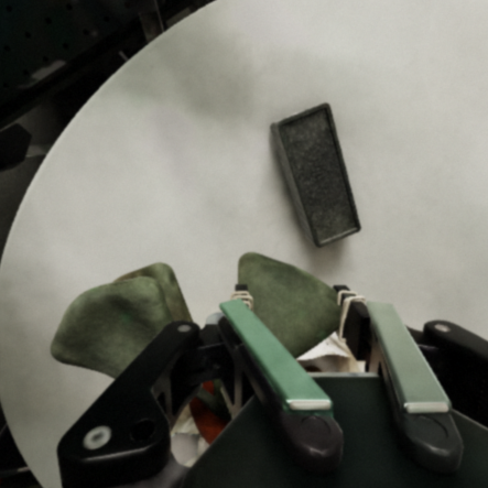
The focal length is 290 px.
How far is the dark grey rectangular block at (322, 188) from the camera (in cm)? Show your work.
Real size ~ 12.5 cm
Edge pixels: (298, 112), (339, 240)
Apparent size = sqrt((339 - 298)**2 + (240 - 112)**2) = 134 px
Depth = focal length * real size / apparent size = 290 * 12.5 / 134 = 27.1 cm
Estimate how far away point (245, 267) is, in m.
0.17
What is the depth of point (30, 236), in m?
0.28
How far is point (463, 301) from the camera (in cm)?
36.7
